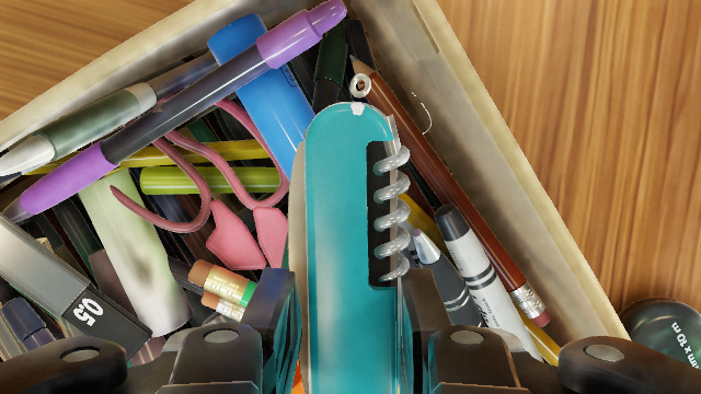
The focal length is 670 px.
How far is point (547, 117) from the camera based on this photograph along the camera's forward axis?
0.949 feet

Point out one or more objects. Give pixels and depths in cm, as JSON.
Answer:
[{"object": "green pen", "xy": [71, 130], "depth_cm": 17.9}, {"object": "white marker", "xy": [489, 292], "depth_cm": 22.6}, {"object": "pink scissors", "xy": [225, 242], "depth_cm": 22.8}, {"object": "grey refill case", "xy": [54, 274], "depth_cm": 22.3}, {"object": "writing implement", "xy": [320, 16], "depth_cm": 18.7}]

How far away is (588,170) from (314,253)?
0.195m

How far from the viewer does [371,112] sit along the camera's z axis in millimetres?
133

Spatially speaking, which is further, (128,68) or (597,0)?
(597,0)

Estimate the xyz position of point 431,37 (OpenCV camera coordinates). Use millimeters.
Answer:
(22, -43, 178)

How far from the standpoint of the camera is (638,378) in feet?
0.284

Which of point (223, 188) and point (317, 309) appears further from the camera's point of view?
point (223, 188)

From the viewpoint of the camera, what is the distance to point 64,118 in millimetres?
181

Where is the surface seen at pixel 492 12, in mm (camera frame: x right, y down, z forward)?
(60, -78, 282)

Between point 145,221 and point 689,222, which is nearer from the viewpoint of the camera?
point 145,221

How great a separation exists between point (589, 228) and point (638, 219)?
0.074 ft

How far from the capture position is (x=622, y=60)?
11.38 inches

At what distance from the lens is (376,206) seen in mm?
137

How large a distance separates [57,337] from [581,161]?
226mm

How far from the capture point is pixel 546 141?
0.954 ft

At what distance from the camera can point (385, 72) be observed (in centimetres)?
27.5

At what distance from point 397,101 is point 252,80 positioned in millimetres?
50
